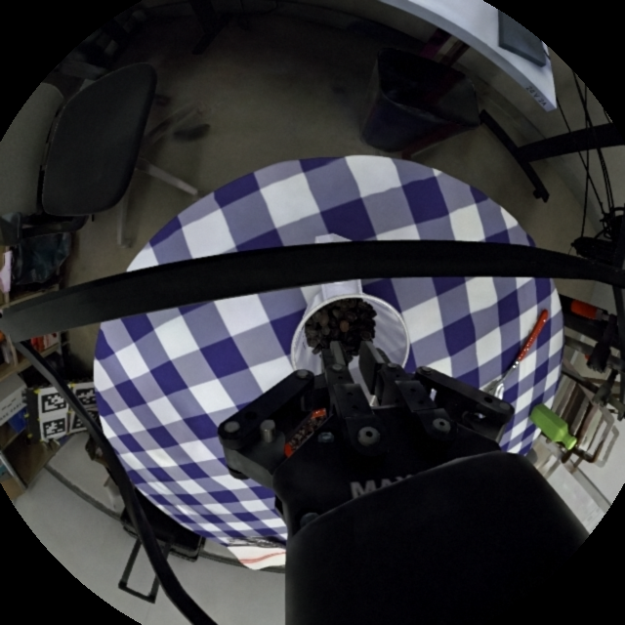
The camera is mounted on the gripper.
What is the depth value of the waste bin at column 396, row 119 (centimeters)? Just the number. 54.2
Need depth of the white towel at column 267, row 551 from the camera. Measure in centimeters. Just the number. 36.6
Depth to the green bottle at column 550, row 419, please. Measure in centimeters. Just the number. 26.0
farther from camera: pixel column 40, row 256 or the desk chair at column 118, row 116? pixel column 40, row 256
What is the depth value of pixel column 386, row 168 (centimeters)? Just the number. 20.6
